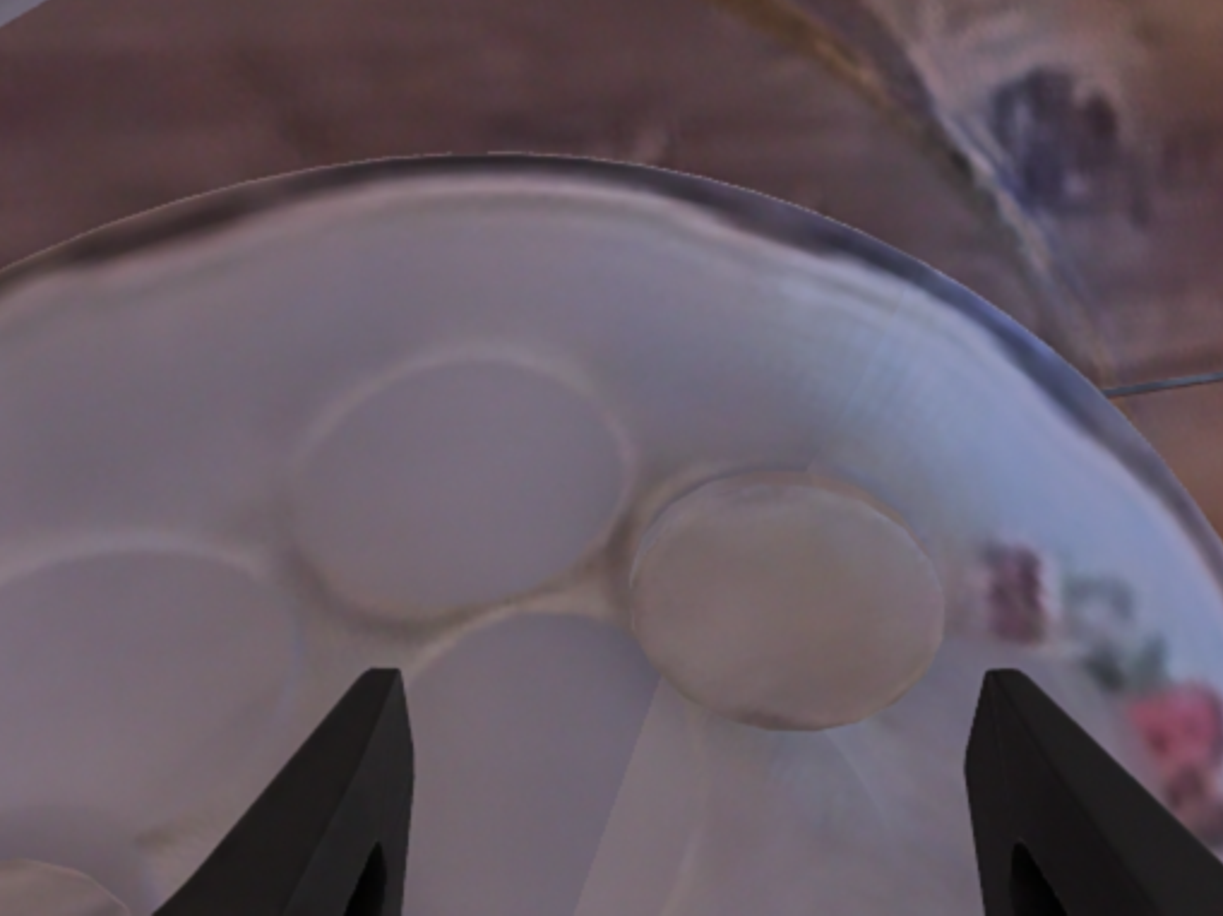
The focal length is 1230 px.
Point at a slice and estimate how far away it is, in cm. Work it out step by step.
Pixel: (806, 597)
Edge pixels: (629, 601), (944, 601)
Span in the image = 944 - 629 = 315 px
Physical span ≈ 4.1 cm
Depth = focal length * physical span / span in the image = 1230 * 4.1 / 315 = 16.0 cm
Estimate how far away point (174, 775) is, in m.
0.150
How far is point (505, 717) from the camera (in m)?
0.164
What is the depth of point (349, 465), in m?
0.140
